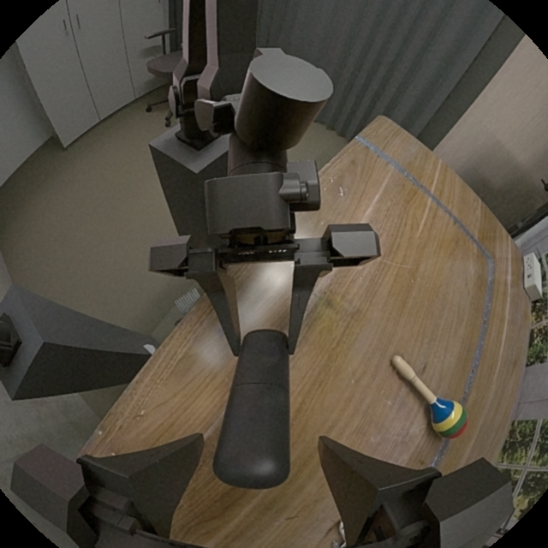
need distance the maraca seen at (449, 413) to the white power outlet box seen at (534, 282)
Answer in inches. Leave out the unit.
21.6
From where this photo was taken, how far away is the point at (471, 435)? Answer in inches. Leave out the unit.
10.8
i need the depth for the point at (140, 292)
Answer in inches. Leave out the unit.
43.2
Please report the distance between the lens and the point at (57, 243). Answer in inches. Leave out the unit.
42.3
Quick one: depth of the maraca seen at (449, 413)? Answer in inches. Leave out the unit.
9.6
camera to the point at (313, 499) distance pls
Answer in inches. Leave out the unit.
8.6
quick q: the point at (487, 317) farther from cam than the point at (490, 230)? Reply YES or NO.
NO.
